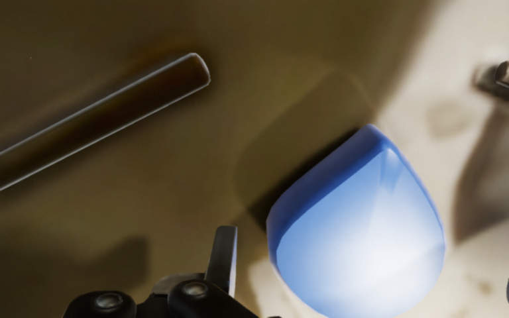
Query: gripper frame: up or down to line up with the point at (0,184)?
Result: up
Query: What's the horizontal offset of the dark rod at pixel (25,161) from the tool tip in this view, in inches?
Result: 4.9 to the left
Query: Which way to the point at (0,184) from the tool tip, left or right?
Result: left
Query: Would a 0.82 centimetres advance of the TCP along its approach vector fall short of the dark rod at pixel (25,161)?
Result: Yep
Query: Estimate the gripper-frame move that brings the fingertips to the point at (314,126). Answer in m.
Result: 0.015 to the left, then 0.032 up, then 0.036 forward
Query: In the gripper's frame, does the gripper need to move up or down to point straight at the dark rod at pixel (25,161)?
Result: up
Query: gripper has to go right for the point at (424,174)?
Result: Yep
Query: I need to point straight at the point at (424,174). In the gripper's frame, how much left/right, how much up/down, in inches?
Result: 1.2 to the right, then 0.5 up
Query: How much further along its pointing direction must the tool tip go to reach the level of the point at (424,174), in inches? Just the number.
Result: 1.5
